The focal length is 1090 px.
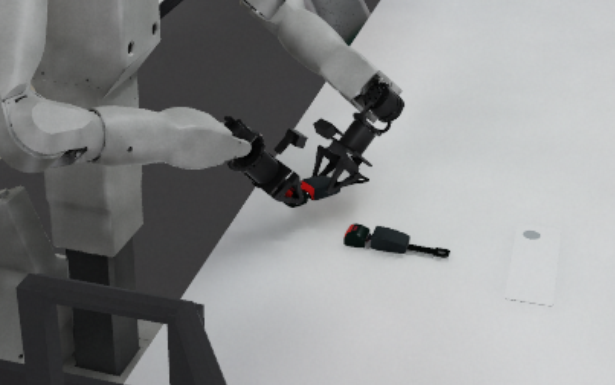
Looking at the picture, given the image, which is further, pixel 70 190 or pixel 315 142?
pixel 315 142

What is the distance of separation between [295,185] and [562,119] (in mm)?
925

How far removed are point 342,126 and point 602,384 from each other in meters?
1.088

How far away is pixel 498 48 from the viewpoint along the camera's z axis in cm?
324.2

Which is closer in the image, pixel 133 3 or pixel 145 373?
pixel 145 373

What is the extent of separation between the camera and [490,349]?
75.70 inches

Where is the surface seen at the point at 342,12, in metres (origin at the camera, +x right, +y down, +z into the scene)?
(0.109, -0.559, 3.382)

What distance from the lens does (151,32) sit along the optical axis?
7.462 ft

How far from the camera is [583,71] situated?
10.145ft

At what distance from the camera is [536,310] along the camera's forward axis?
2.031 metres

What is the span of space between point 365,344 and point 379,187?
0.595m

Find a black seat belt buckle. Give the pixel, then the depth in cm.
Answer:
[380,237], 218.7 cm

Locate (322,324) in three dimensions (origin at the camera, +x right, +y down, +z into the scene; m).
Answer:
(0.027, 0.238, 1.974)

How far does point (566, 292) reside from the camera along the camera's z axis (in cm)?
208.8

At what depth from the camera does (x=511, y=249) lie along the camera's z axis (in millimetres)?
2221

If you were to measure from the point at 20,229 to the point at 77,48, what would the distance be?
546 millimetres

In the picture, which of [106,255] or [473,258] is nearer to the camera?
[473,258]

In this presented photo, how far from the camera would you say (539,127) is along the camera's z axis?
2748 millimetres
